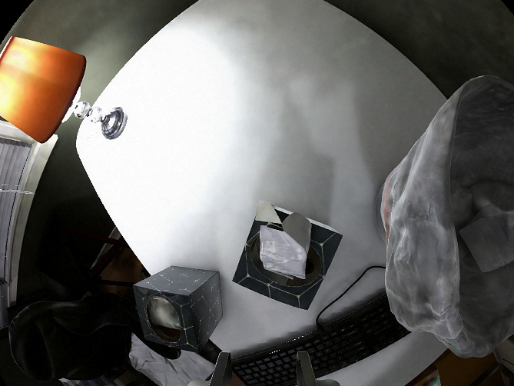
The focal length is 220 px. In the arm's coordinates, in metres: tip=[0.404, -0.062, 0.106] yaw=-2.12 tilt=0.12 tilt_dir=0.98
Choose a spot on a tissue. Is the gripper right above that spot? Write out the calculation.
Tissue: pixel (276, 257)
Where the gripper would land: (280, 285)
Gap right in the image ≈ -0.002 m
Gap up in the image ≈ 0.044 m
Image right, in the arm's axes = (cos(yaw), sin(yaw)) = (cos(-2.12), sin(-2.12)) = (-0.522, -0.853)
Image up, in the arm's axes = (-sin(yaw), cos(yaw)) = (0.853, -0.522)
Move = gap right · image right + gap up · image up = -0.002 · (-0.522, -0.853) + 0.044 · (0.853, -0.522) = (0.039, -0.021) m
New position = tip + move = (0.404, -0.062) + (0.039, -0.021) = (0.443, -0.083) m
Distance to move = √(0.039² + (-0.021)²) = 0.044 m
Lined up (within 0.02 m)? 0.044 ≥ 0.02, so no
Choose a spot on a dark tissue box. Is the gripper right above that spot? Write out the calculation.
Dark tissue box: pixel (177, 313)
Where the gripper would land: (280, 285)
Gap right in the image ≈ -0.155 m
Gap up in the image ≈ -0.062 m
Image right, in the arm's axes = (cos(yaw), sin(yaw)) = (cos(-2.12), sin(-2.12)) = (-0.522, -0.853)
Image up, in the arm's axes = (-sin(yaw), cos(yaw)) = (0.853, -0.522)
Move = gap right · image right + gap up · image up = -0.155 · (-0.522, -0.853) + (-0.062) · (0.853, -0.522) = (0.028, 0.165) m
New position = tip + move = (0.404, -0.062) + (0.028, 0.165) = (0.432, 0.103) m
Distance to move = √(0.028² + 0.165²) = 0.167 m
Lined up (within 0.02 m)? 0.167 ≥ 0.02, so no
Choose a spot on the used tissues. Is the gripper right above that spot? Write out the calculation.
Used tissues: pixel (482, 229)
Where the gripper would land: (280, 285)
Gap right in the image ≈ 0.263 m
Gap up in the image ≈ 0.073 m
Image right, in the arm's axes = (cos(yaw), sin(yaw)) = (cos(-2.12), sin(-2.12)) = (-0.522, -0.853)
Image up, in the arm's axes = (-sin(yaw), cos(yaw)) = (0.853, -0.522)
Move = gap right · image right + gap up · image up = 0.263 · (-0.522, -0.853) + 0.073 · (0.853, -0.522) = (-0.075, -0.262) m
New position = tip + move = (0.404, -0.062) + (-0.075, -0.262) = (0.329, -0.324) m
Distance to move = √((-0.075)² + (-0.262)²) = 0.273 m
Lined up (within 0.02 m)? 0.273 ≥ 0.02, so no
